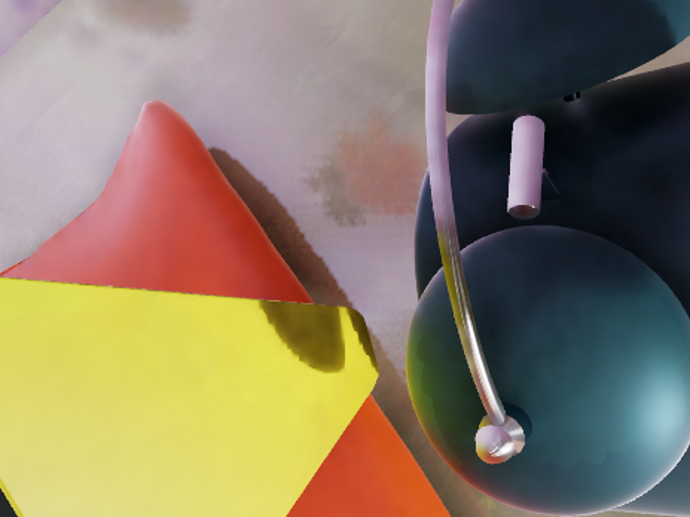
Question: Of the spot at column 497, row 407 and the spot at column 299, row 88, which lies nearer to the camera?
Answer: The spot at column 497, row 407

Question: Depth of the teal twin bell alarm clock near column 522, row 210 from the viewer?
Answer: About 6.8 centimetres

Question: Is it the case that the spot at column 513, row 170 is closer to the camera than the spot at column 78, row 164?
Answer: Yes

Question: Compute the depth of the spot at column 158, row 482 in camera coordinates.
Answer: About 7.5 centimetres

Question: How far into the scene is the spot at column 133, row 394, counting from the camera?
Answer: About 7.6 centimetres

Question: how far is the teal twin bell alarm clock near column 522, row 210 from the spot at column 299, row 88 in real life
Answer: About 16.6 centimetres

